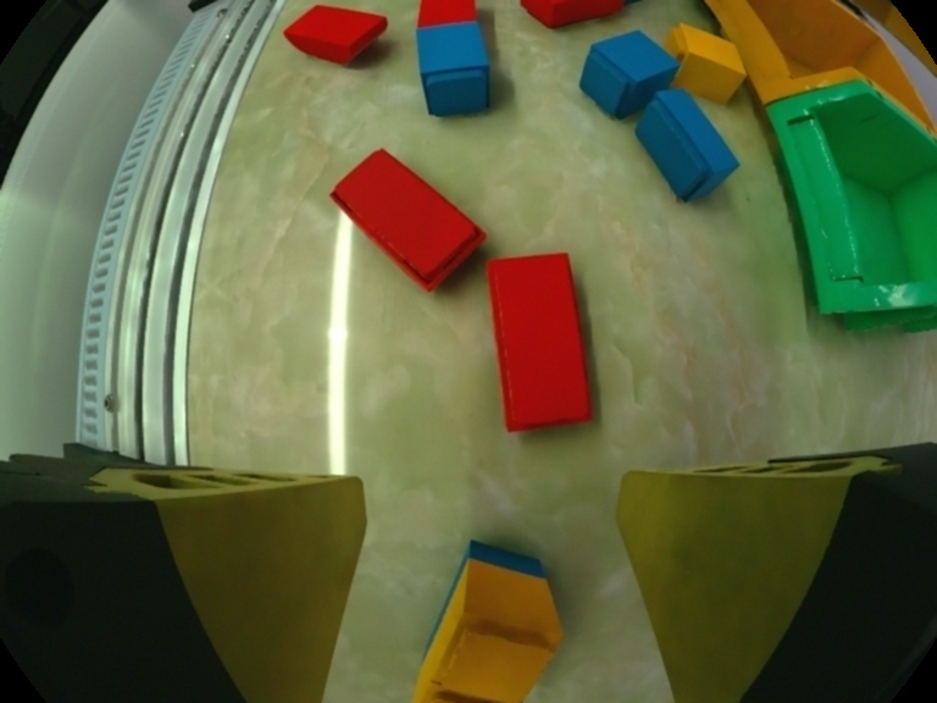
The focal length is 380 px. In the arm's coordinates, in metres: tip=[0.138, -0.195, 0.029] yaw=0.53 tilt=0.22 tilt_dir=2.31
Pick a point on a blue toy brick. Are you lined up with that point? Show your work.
Blue toy brick: pixel (702, 155)
Where the gripper would land: (490, 454)
Gap right in the picture ~ 0.094 m
Gap up in the picture ~ 0.125 m
Picture right, in the arm's axes = (cos(yaw), sin(yaw)) = (cos(0.53), sin(0.53)) = (0.863, 0.506)
Picture up, in the arm's axes = (-sin(yaw), cos(yaw)) = (-0.506, 0.863)
Move = gap right * picture right + gap up * picture up = 0.094 * (0.863, 0.506) + 0.125 * (-0.506, 0.863) = (0.018, 0.155) m
New position = tip + move = (0.138, -0.195) + (0.018, 0.155) = (0.156, -0.040) m
Length of the move = sqrt(0.018**2 + 0.155**2) = 0.156 m
Lined up (within 0.02 m)? 0.156 >= 0.02, so no
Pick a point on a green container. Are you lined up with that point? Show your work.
Green container: pixel (858, 206)
Where the gripper would land: (490, 454)
Gap right in the picture ~ 0.265 m
Gap up in the picture ~ 0.144 m
Picture right, in the arm's axes = (cos(yaw), sin(yaw)) = (cos(0.53), sin(0.53)) = (0.863, 0.506)
Picture up, in the arm's axes = (-sin(yaw), cos(yaw)) = (-0.506, 0.863)
Move = gap right * picture right + gap up * picture up = 0.265 * (0.863, 0.506) + 0.144 * (-0.506, 0.863) = (0.156, 0.258) m
New position = tip + move = (0.138, -0.195) + (0.156, 0.258) = (0.294, 0.063) m
Length of the move = sqrt(0.156**2 + 0.258**2) = 0.301 m
Lined up (within 0.02 m)? 0.301 >= 0.02, so no
